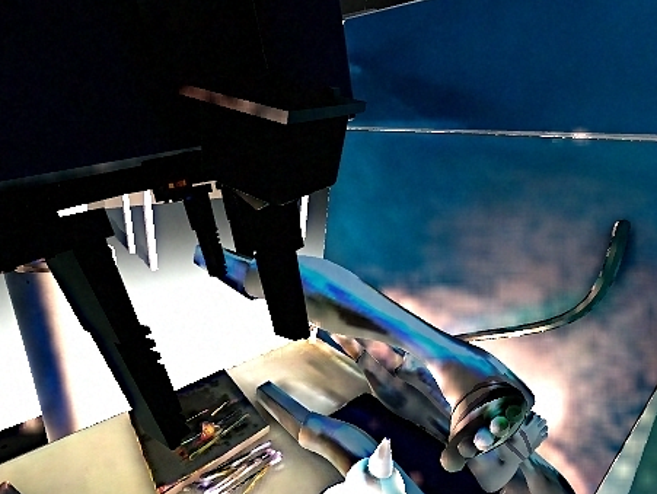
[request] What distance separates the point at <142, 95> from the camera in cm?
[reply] Its depth is about 7.6 cm.
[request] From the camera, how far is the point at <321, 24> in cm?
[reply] Depth: 12.9 cm.
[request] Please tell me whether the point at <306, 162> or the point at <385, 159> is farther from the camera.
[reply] I'd go with the point at <385, 159>.
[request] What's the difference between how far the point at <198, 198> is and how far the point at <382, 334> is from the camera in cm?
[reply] It's 5.2 cm farther away.
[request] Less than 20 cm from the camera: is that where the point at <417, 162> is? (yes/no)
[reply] No
